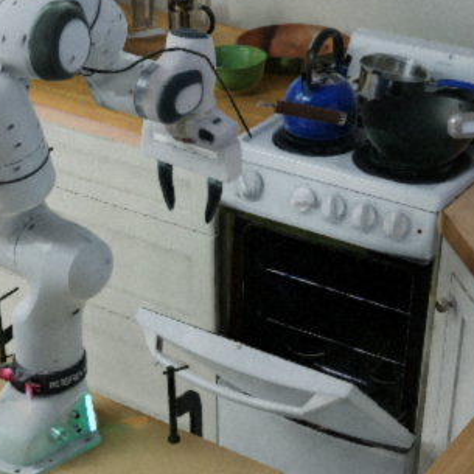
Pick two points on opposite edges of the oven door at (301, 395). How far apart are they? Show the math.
Real size ≈ 61.4 cm
Edges: (146, 339), (414, 436)
Size in pixels = √((414 − 146)² + (436 − 339)²) = 285 px
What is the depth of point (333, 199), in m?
2.423
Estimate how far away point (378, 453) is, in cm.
264.7
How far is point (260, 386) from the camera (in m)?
2.445
